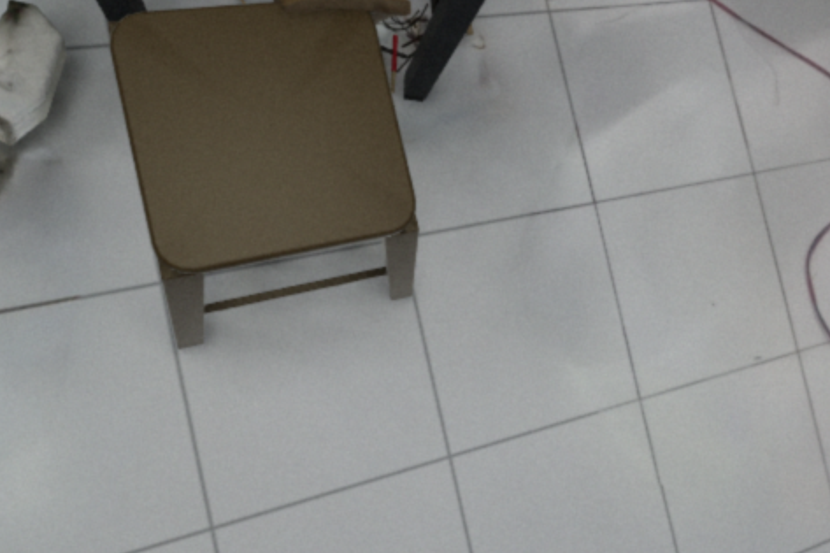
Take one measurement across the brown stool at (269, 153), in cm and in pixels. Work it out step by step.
Actual size ≈ 26.6 cm
Endpoints: (138, 182), (398, 126)
Size in the image = √((398 - 138)² + (182 - 126)²) = 266 px
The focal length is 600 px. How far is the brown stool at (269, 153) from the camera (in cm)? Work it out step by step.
Distance = focal length · actual size / size in the image = 600 · 26.6 / 266 = 60.0 cm
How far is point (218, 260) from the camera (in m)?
0.600
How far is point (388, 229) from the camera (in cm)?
65.2
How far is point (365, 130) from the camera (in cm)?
65.5
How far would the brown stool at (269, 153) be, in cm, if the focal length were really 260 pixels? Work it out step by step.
Distance = focal length · actual size / size in the image = 260 · 26.6 / 266 = 26.0 cm
